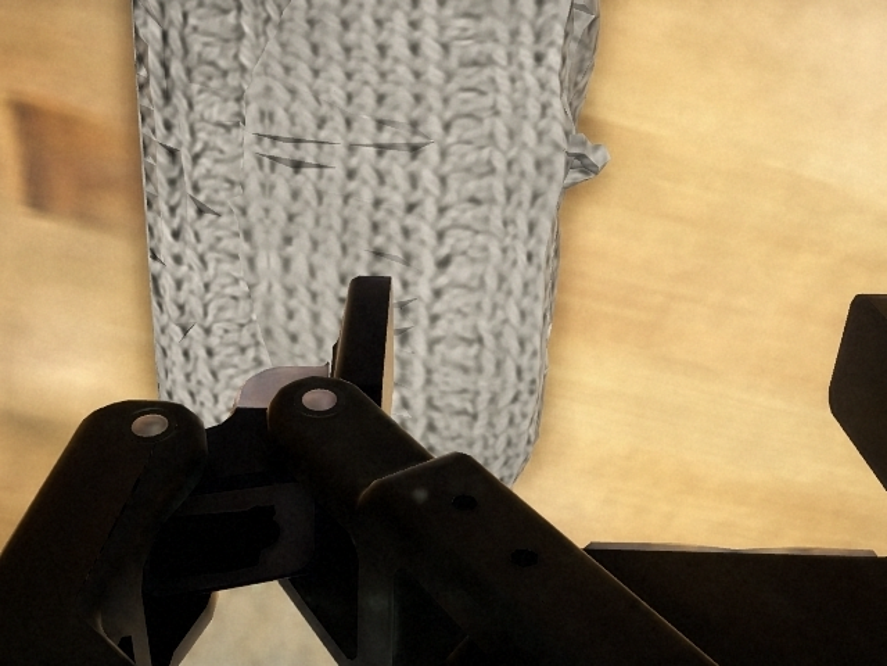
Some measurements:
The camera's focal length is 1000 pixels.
**From the TCP, which is closer: point (x=110, y=305) or point (x=552, y=466)?**
point (x=552, y=466)

**How far must the end effector move forward until its tips are level with point (x=426, y=271)? No need to be exact.**
0.06 m

**How far do the fingertips need to slide left or right to match up with point (x=426, y=271)? No need to be exact.**
left: 0.03 m

